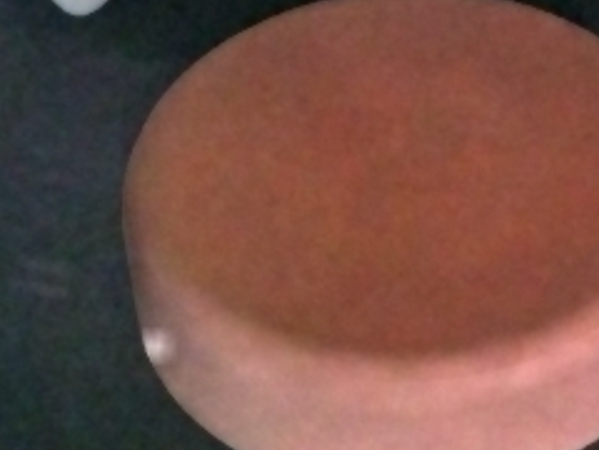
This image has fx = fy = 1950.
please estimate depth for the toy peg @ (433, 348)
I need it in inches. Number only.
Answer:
4.0
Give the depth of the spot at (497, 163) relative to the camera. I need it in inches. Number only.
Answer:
4.4
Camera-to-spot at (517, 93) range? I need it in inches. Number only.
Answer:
4.6
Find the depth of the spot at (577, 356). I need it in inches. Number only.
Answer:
4.1
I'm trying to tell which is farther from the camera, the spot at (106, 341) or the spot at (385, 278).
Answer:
spot at (106, 341)
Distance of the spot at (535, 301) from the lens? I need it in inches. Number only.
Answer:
4.1
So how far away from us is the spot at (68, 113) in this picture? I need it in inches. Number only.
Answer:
5.5
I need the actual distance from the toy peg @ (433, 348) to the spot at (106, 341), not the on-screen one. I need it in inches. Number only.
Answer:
2.0
